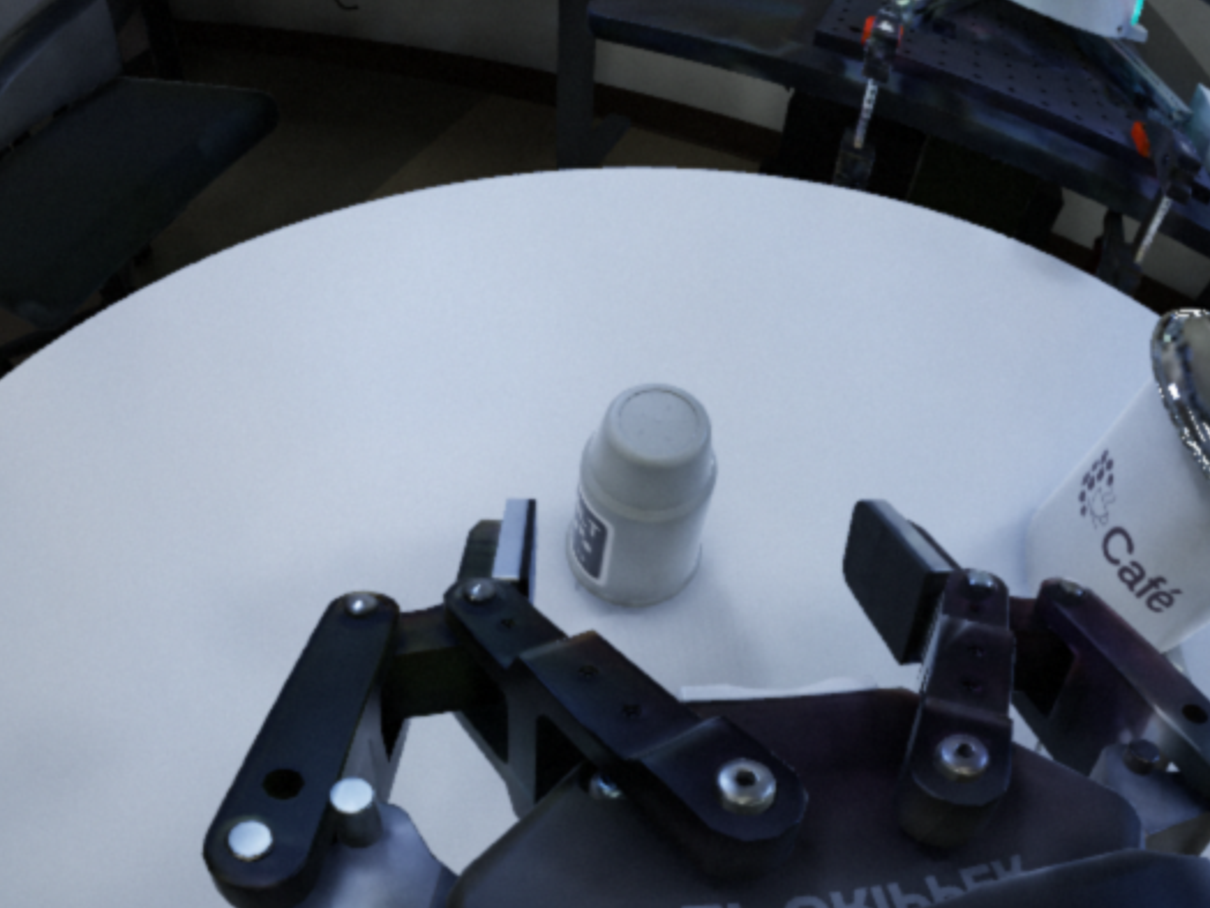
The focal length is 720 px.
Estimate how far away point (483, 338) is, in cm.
30.3
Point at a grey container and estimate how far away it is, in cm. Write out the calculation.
Location: (608, 534)
Endpoints: (577, 482), (708, 507)
Span in the image = √((708 − 577)² + (507 − 482)²) = 133 px
Physical span ≈ 3.7 cm
Distance = focal length × physical span / span in the image = 720 × 3.7 / 133 = 20.0 cm
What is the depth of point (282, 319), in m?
0.31
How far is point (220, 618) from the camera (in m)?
0.22
